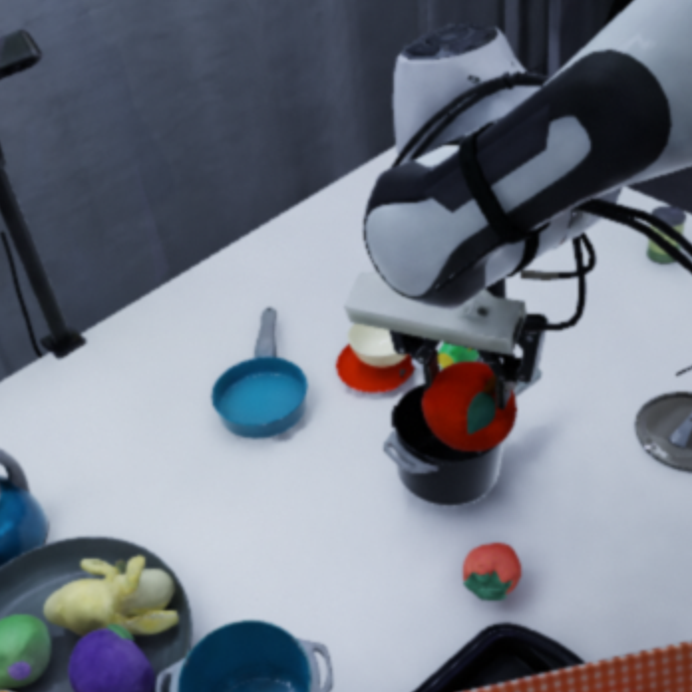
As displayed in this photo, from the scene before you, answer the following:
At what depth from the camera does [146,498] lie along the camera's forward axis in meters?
1.09

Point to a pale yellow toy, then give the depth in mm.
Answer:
(146, 589), 932 mm

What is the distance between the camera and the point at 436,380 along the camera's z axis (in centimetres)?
91.4

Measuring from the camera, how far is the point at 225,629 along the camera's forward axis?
0.87m

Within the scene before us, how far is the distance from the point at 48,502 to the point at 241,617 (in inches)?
10.98

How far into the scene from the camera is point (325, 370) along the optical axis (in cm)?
120.5

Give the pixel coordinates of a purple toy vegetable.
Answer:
(108, 673)

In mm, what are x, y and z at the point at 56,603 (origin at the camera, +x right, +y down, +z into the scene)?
(-274, 243, 927)

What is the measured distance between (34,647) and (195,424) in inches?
13.21

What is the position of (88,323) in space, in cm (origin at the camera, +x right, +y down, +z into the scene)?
(-51.5, -4.6, 194.6)

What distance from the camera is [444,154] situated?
62.9cm

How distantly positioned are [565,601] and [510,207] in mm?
529

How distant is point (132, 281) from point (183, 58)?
17.90 inches

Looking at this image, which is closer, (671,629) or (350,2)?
(671,629)

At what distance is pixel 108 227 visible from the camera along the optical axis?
1882 mm

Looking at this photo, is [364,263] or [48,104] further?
[48,104]

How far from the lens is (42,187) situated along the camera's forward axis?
1.73m

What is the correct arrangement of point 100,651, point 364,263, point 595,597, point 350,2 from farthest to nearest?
point 350,2
point 364,263
point 595,597
point 100,651

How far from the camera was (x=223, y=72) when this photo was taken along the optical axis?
1970 millimetres
